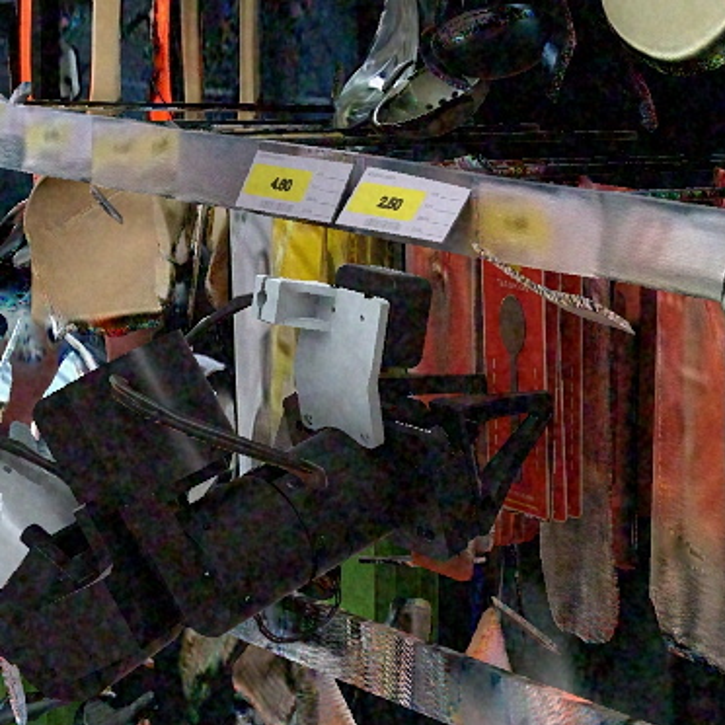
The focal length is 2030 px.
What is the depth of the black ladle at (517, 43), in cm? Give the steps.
Actual size ≈ 10.2 cm
Endpoints: (429, 25), (638, 70)
Size in the image = √((638 - 429)² + (70 - 25)²) = 214 px
Distance = focal length · actual size / size in the image = 2030 · 10.2 / 214 = 96.8 cm
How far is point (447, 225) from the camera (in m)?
0.89
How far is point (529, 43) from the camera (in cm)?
94.8
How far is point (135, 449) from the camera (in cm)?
86.3
